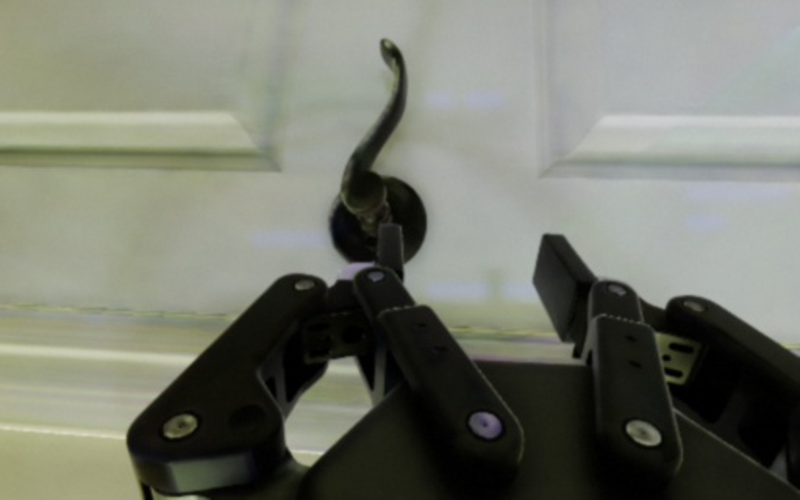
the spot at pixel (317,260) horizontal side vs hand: left
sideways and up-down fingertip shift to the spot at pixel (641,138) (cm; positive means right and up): (+14, +1)
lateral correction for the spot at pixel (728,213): right
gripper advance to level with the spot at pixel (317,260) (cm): 11
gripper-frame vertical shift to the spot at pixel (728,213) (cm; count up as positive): -3
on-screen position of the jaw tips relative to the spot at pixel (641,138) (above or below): below
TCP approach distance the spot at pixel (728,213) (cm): 11
